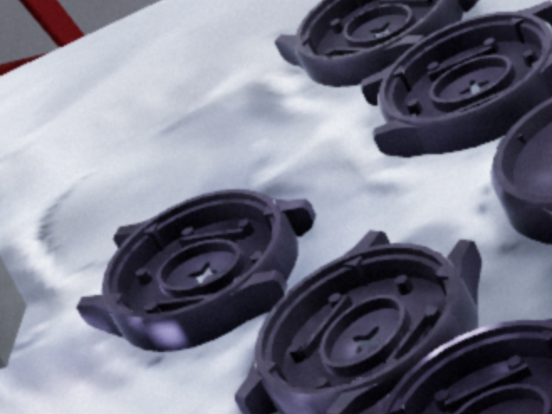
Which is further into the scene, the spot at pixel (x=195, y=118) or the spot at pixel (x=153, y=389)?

The spot at pixel (x=195, y=118).

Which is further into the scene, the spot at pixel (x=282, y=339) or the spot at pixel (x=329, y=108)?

The spot at pixel (x=329, y=108).

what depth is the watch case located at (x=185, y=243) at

16.9 inches.

